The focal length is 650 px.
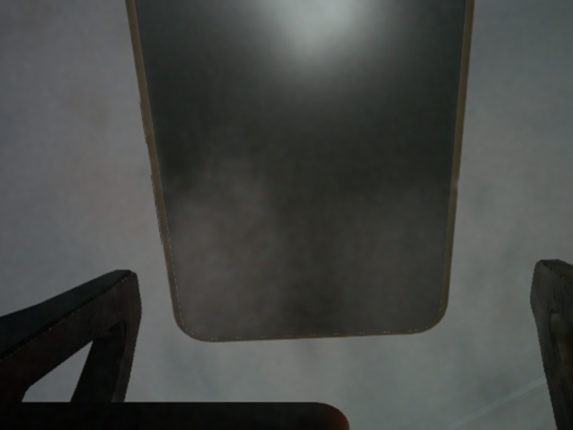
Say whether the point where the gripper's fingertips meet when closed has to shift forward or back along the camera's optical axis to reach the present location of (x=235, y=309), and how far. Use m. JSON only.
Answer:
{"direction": "forward", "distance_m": 0.024}

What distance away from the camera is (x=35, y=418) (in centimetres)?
7.5

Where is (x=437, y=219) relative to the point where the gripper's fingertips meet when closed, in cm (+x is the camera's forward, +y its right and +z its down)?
(1.0, 2.8, -1.7)

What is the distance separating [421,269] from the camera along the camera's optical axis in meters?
0.174

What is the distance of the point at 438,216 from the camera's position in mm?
166

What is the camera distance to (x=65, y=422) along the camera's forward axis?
0.075 meters

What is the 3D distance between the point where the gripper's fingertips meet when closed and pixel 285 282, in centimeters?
2.3

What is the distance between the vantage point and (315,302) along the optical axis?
0.179m

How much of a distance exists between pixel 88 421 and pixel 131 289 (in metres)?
0.077

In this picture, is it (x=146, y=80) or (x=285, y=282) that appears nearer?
(x=146, y=80)

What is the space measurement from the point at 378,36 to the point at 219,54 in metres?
0.036

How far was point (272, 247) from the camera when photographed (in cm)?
17.1

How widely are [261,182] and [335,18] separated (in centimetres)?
4.3

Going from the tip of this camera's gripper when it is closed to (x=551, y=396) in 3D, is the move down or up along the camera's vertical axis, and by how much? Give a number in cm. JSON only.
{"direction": "down", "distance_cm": 2.1}

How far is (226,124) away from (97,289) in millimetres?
48

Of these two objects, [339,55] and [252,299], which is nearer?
[339,55]

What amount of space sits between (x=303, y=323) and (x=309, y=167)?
0.156ft

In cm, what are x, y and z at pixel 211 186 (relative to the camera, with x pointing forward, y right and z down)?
(16.3, -1.9, -0.7)

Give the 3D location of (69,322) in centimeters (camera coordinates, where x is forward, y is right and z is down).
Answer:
(11.6, -3.8, 1.9)

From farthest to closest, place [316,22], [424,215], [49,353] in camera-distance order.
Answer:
[424,215], [316,22], [49,353]

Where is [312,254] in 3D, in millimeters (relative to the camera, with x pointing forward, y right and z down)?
(172, 7, 10)

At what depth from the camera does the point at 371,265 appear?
173 millimetres

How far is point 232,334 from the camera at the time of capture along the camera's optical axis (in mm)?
184

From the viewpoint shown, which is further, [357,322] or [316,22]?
[357,322]

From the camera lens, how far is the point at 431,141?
6.17 inches

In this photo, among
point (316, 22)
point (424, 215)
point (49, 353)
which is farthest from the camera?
point (424, 215)

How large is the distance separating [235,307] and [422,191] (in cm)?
6.0
